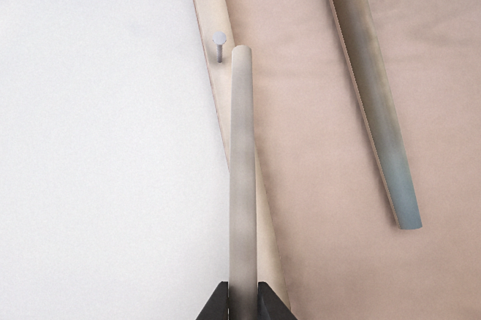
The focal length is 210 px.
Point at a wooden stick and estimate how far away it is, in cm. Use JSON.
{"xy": [237, 293], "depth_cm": 7.4}
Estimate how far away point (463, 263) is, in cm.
15.3
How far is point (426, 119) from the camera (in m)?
0.16
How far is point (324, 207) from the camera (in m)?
0.15
